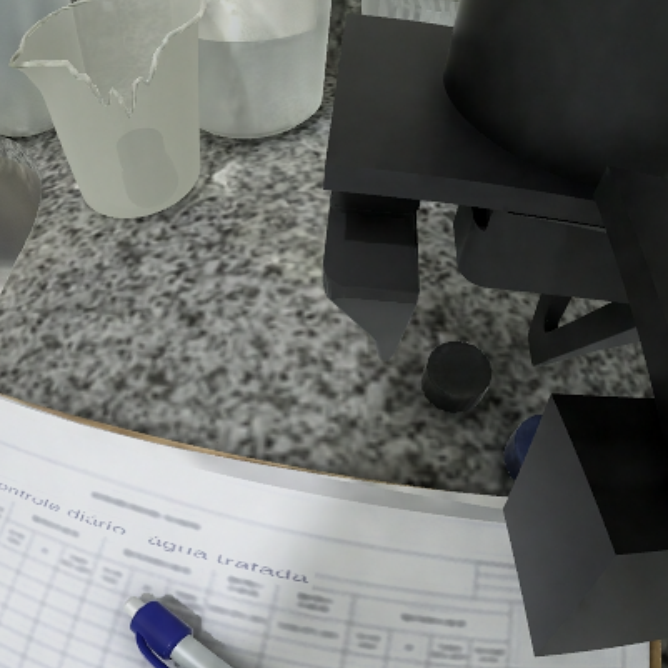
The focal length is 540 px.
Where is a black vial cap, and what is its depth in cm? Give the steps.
Pixel: (467, 377)
Edge pixels: (439, 409), (472, 345)
Apparent size = √((472 − 439)² + (409 − 345)²) = 72 px
True size ≈ 2.7 cm
Distance = focal length × true size / apparent size = 540 × 2.7 / 72 = 20.2 cm
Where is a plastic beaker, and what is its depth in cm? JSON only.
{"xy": [104, 85], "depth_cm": 24.0}
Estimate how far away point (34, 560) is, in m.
0.137
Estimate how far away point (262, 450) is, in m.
0.181
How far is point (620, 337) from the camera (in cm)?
13.5
